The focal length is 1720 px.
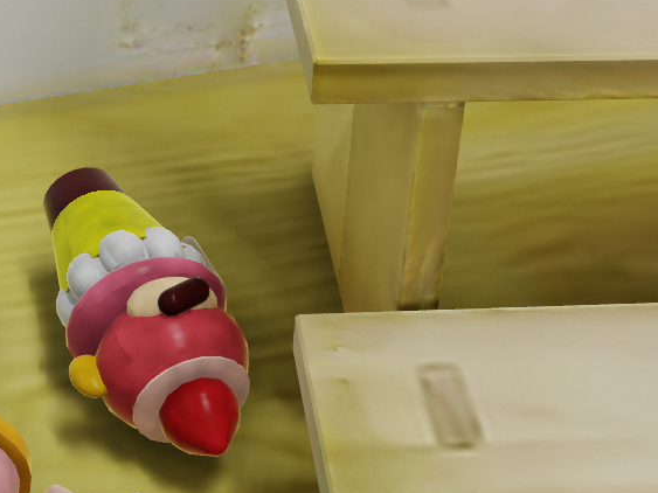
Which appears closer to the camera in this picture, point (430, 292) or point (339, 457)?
point (339, 457)

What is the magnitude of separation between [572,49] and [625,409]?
71 millimetres

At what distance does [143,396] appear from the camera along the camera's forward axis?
373 millimetres

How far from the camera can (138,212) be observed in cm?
41.1

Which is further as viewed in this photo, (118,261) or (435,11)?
(118,261)

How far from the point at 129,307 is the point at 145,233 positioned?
25 mm

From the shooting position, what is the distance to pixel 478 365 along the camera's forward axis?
13.61 inches

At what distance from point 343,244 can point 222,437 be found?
0.268 ft

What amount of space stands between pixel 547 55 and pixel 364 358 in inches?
2.76

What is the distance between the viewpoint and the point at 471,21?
341 millimetres

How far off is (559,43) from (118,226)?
0.120 m

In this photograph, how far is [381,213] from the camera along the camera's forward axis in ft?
1.249

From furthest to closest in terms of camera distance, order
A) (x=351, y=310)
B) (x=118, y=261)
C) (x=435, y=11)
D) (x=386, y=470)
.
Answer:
(x=351, y=310)
(x=118, y=261)
(x=435, y=11)
(x=386, y=470)

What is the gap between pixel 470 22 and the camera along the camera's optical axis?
0.341 meters

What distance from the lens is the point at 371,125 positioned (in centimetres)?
39.1

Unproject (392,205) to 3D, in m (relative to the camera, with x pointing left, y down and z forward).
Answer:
(-0.014, -0.009, 0.368)

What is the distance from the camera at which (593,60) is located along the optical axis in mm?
333

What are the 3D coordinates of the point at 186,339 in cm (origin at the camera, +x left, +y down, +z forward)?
(3.1, 2.0, 37.5)

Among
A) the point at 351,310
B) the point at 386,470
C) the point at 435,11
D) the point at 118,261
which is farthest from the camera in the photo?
the point at 351,310

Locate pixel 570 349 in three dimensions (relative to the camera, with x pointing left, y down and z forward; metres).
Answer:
(-0.049, 0.021, 0.352)

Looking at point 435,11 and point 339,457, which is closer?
point 339,457

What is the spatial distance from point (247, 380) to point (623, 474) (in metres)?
0.097

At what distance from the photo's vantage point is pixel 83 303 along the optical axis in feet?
1.268
